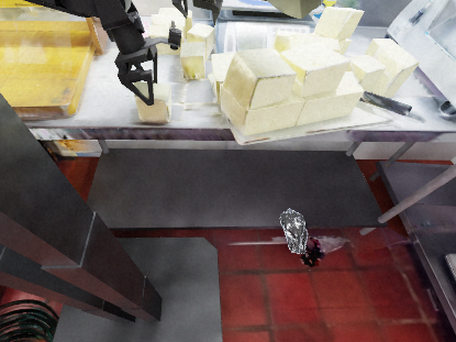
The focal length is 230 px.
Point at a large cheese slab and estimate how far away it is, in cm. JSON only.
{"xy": [331, 99], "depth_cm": 53.0}
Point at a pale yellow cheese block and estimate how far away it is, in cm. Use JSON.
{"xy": [149, 114], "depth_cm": 54.6}
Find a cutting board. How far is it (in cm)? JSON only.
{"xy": [368, 112], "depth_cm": 61.3}
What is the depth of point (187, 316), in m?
0.864
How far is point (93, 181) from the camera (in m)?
1.279
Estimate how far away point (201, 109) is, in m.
0.599
